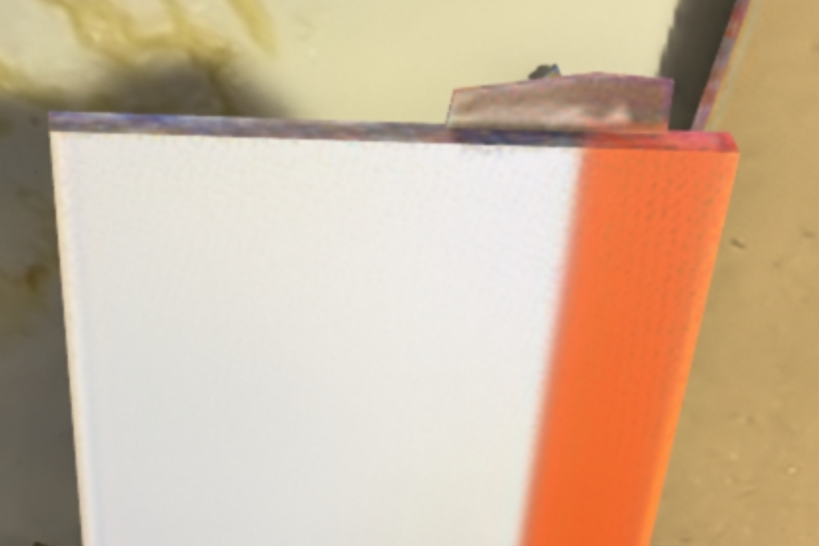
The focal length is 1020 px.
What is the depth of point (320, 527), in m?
0.105
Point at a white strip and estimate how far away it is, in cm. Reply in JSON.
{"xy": [438, 353], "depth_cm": 9.5}
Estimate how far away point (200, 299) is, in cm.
9.3
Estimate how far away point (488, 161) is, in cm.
8.7
